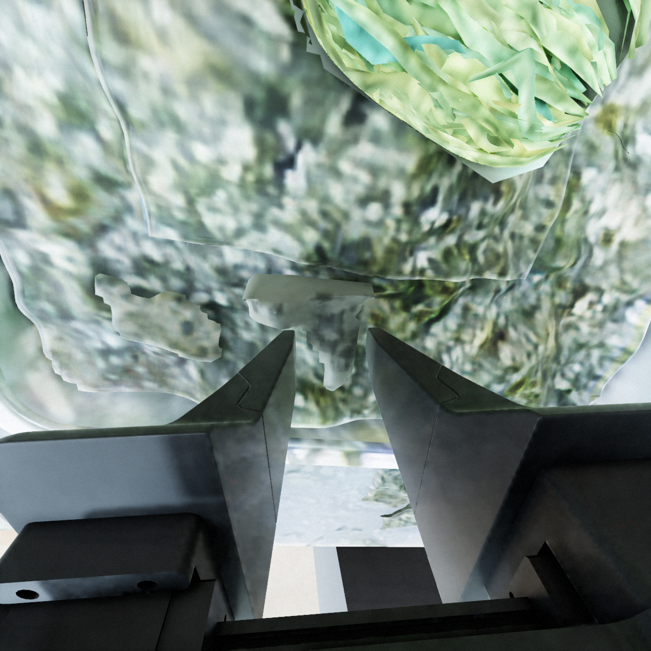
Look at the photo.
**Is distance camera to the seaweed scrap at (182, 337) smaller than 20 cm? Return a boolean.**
True

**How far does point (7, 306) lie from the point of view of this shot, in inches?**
4.4 in.

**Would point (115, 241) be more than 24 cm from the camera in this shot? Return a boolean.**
False

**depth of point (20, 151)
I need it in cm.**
8.6 cm.

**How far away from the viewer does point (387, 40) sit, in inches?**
2.5 in.

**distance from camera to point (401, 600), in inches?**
12.6 in.

